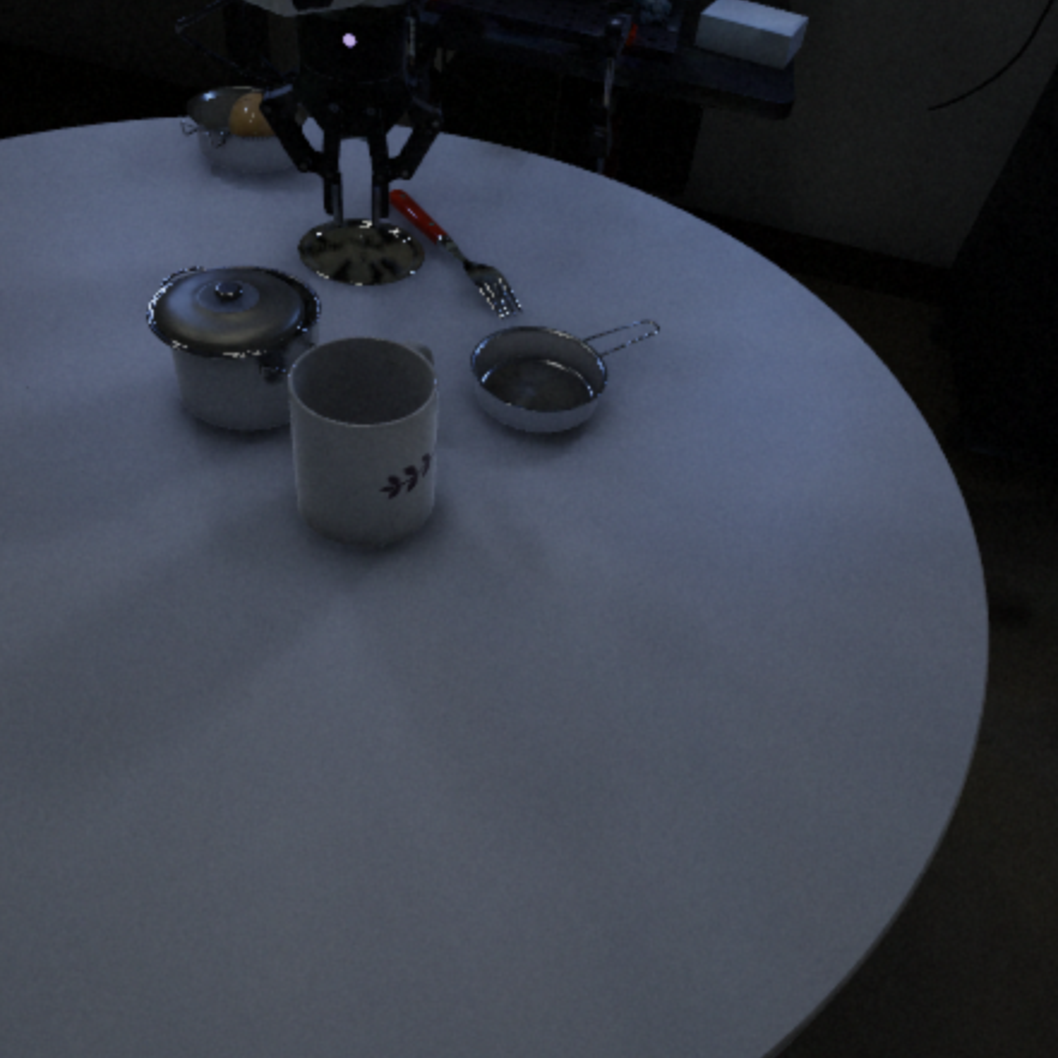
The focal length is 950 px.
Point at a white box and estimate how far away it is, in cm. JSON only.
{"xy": [720, 34], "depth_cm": 103.6}
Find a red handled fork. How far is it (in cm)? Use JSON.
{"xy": [440, 241], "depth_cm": 80.7}
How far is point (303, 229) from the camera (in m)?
0.801
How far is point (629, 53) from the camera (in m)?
0.995
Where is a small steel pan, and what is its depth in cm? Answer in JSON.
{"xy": [536, 365], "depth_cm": 72.5}
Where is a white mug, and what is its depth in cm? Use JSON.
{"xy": [341, 493], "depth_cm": 53.7}
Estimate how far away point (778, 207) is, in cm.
229.0
